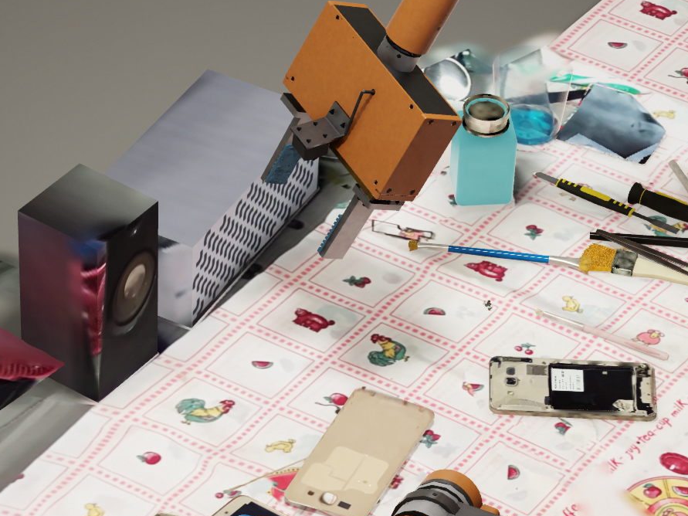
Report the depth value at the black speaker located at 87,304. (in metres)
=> 2.90 m
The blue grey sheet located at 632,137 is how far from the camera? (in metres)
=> 3.27 m
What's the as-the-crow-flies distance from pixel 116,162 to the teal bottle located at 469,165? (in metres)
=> 0.33 m
